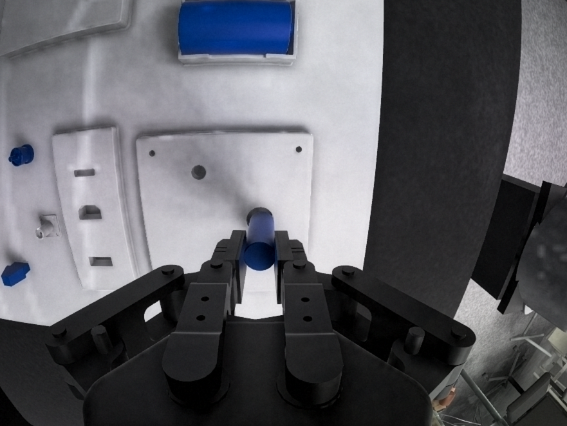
the small blue block at x=14, y=276 or the point at x=539, y=129 farther away: The point at x=539, y=129.
viewer distance to the small blue stepped cylinder at x=22, y=157: 144 mm.
range the point at x=376, y=163 to the small blue stepped cylinder at x=22, y=157: 252 mm.
